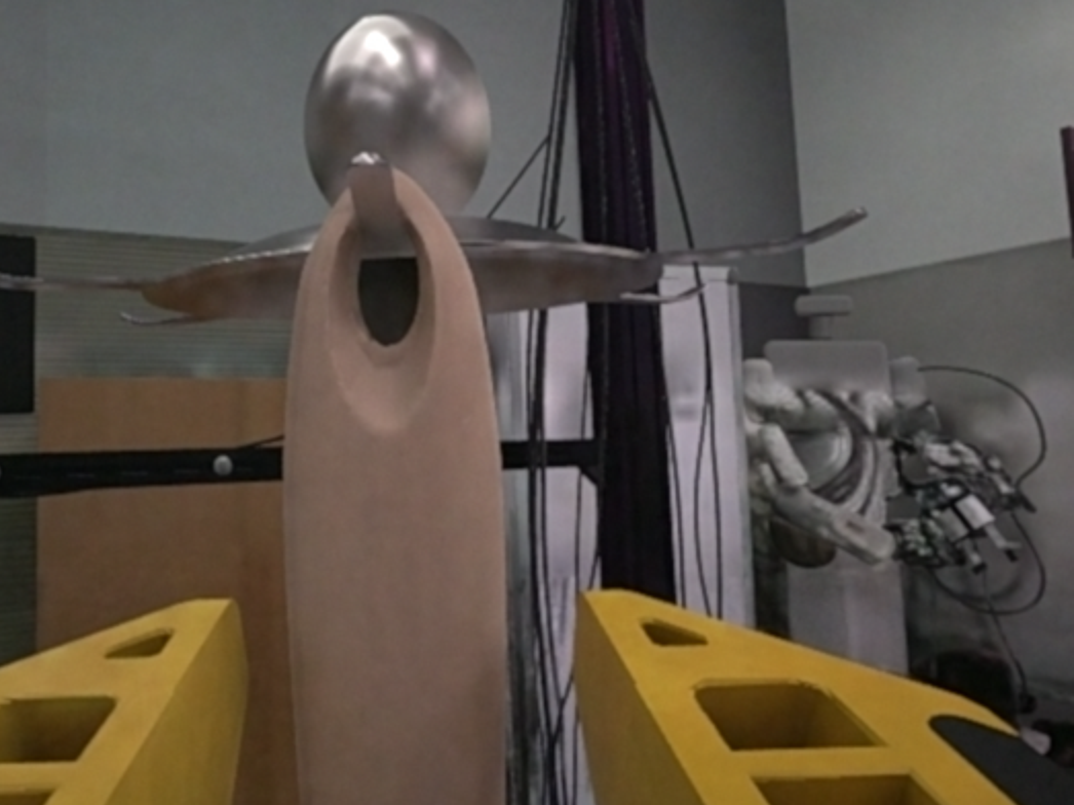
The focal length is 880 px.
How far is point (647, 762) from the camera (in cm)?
7.0
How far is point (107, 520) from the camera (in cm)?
164.1
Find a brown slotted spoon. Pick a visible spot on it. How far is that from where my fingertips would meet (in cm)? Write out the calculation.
Where the fingertips would meet: at (403, 630), depth ≈ 9.7 cm
Brown slotted spoon: at (407, 419), depth ≈ 8.9 cm
Ahead = object depth - fingertip depth = 8.9 - 9.7 = -0.8 cm
Right of the fingertips ≈ 0.1 cm
Down from the fingertips ≈ -2.4 cm
Total distance = √(ahead² + right² + down²) = √((-0.8)² + 0.1² + (-2.4)²) = 2.5 cm
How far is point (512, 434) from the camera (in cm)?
197.1
